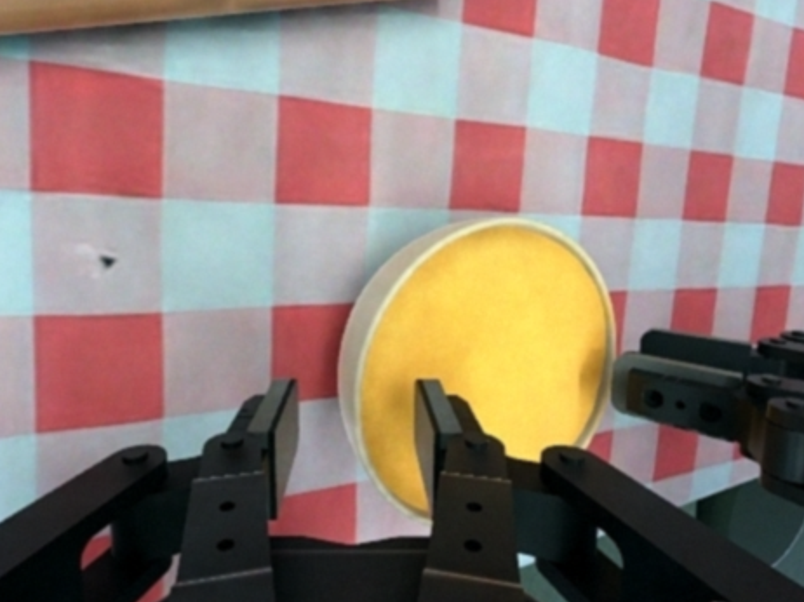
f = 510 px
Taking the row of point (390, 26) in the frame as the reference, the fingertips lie below it.
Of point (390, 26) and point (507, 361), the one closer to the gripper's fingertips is point (507, 361).
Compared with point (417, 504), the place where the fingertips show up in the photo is higher.
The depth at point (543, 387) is 202 mm.
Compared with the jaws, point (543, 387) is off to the right.
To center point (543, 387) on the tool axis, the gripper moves 73 mm to the right and 11 mm down.
